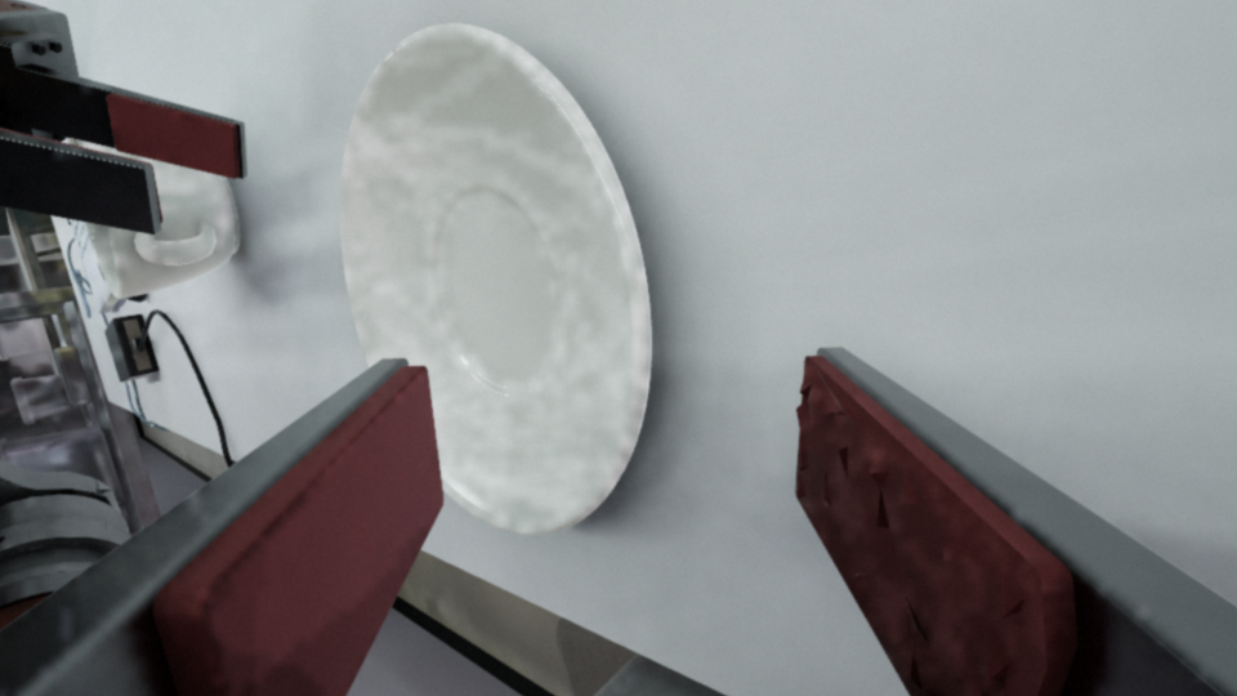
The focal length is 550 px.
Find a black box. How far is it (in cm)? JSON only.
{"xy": [137, 360], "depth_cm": 70.3}
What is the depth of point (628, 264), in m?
0.117
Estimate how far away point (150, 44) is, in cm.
40.8
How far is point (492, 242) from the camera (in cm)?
17.2
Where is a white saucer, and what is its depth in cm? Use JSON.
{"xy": [525, 335], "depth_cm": 17.2}
